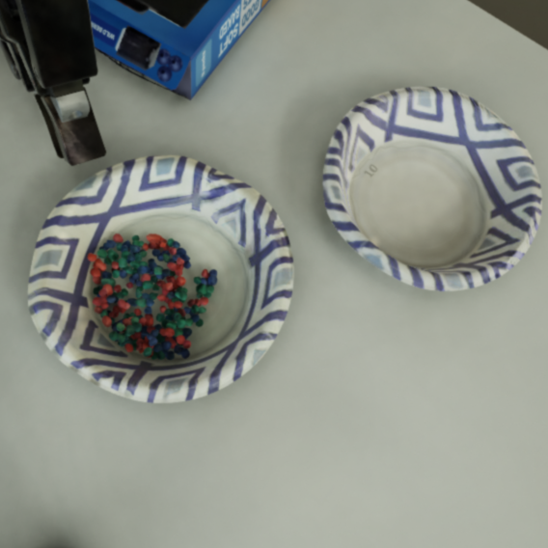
### Depth reading at the spot at pixel (472,528) in mm?
294 mm.

### depth of the empty patterned paper bowl near (397,169)
I need it in mm.
364 mm.

### What's the straight distance from the spot at pixel (374,411) over to the spot at pixel (407,348) in mm?
47 mm.

### Find the real distance, not the image one, between the spot at pixel (472,528) and the empty patterned paper bowl near (397,169). I need it in mm.
241 mm.

